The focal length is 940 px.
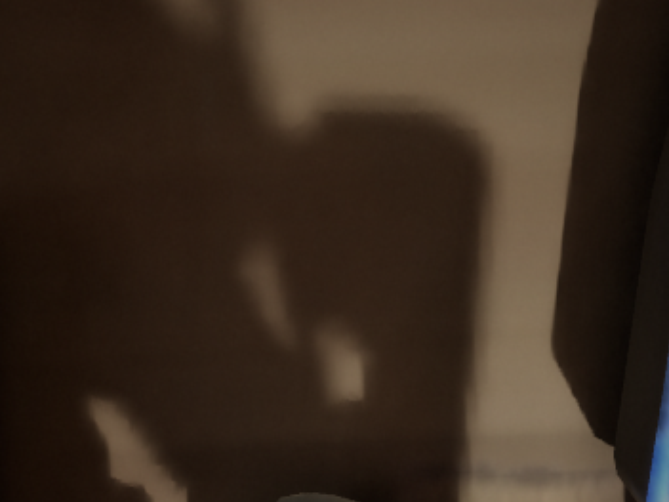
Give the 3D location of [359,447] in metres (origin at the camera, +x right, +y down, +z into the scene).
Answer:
(0.004, 0.031, 0.149)

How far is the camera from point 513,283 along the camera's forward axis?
0.475 ft

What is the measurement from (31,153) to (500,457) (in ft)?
0.28

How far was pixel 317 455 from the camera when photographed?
0.491ft

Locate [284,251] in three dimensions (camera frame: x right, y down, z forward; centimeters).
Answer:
(-0.8, 0.0, 14.7)

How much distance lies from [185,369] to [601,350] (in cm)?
6.5

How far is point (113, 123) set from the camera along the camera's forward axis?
0.480ft

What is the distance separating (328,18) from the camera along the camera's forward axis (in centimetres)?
14.2

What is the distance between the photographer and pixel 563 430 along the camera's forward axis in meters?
0.15

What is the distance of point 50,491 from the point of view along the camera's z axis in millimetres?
153

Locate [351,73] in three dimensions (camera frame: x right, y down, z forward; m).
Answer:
(0.003, -0.026, 0.143)

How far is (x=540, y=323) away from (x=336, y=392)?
0.03 metres

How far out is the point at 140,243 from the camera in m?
0.15

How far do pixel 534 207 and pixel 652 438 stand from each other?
3.9 centimetres

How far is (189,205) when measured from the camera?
14.7 centimetres

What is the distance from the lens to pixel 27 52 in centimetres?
14.6

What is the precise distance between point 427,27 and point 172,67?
0.127 feet

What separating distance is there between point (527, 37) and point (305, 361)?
0.196ft
